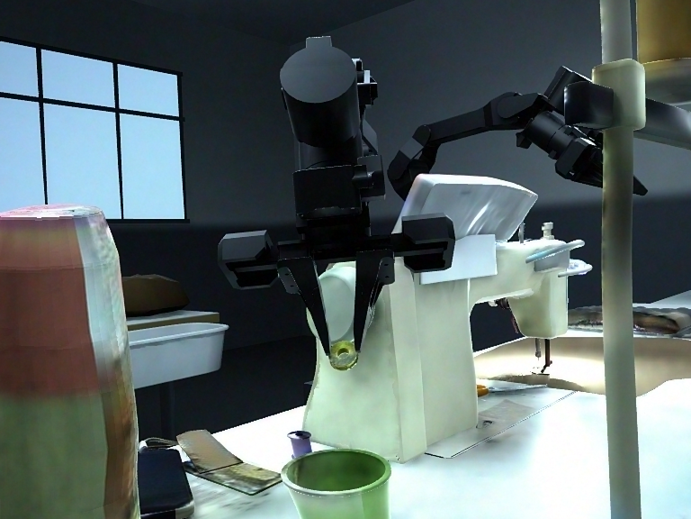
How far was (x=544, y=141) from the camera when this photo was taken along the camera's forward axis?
1019 millimetres

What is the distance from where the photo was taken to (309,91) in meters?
0.448

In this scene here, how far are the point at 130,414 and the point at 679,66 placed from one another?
0.420 metres

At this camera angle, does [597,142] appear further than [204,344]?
No

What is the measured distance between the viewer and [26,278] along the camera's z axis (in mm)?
355

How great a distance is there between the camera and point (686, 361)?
1.024 metres

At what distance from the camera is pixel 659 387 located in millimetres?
867

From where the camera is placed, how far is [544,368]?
0.974 meters

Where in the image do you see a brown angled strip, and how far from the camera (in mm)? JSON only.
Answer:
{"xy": [251, 474], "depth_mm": 595}

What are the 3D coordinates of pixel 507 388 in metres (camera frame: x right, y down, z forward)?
(0.230, 0.182, 0.866)

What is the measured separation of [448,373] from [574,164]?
0.421 metres

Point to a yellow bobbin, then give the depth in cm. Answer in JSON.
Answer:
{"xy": [348, 348], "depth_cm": 47.1}

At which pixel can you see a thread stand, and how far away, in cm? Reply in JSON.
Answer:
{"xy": [623, 107], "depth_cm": 35.6}

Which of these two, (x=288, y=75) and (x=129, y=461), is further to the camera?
(x=288, y=75)

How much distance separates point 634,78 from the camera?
0.357m

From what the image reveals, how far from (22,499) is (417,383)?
381 mm

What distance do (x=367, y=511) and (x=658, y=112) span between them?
334mm

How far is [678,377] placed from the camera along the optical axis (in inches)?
36.18

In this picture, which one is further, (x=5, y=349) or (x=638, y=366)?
(x=638, y=366)

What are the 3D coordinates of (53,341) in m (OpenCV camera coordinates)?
(-0.169, 0.048, 0.354)
